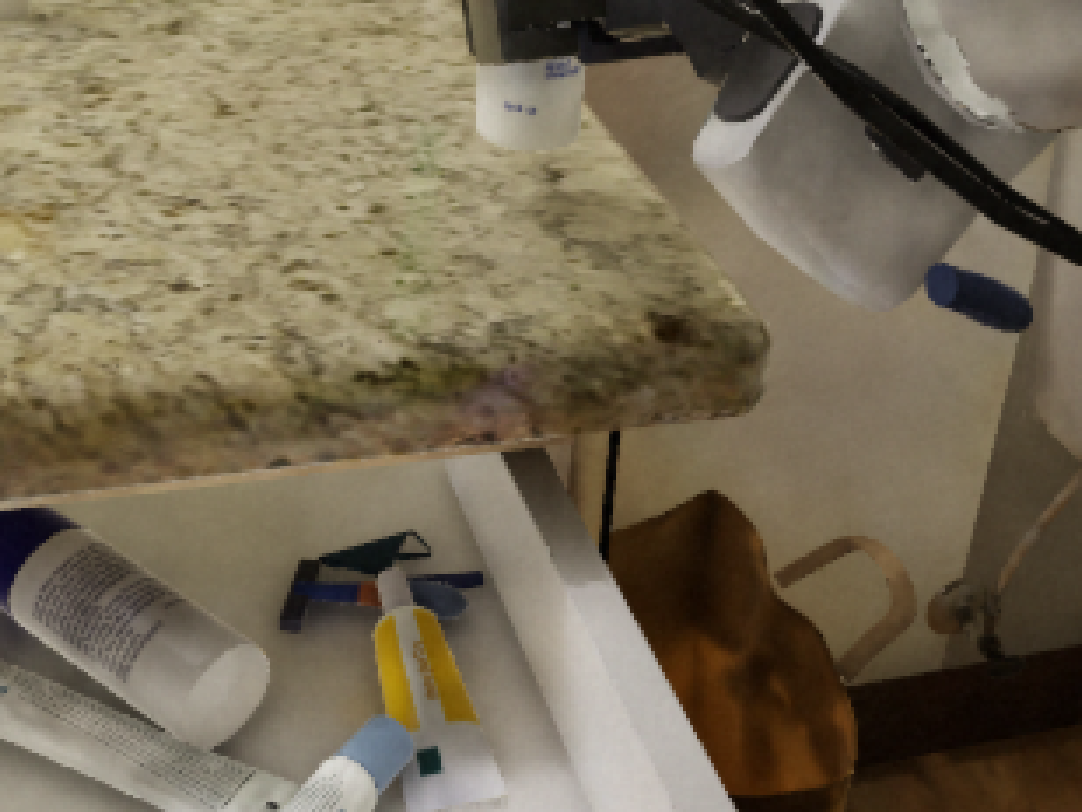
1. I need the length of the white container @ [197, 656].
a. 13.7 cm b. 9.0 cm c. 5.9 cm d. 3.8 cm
b
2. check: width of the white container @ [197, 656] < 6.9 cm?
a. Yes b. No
a
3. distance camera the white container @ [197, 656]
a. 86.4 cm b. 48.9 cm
b
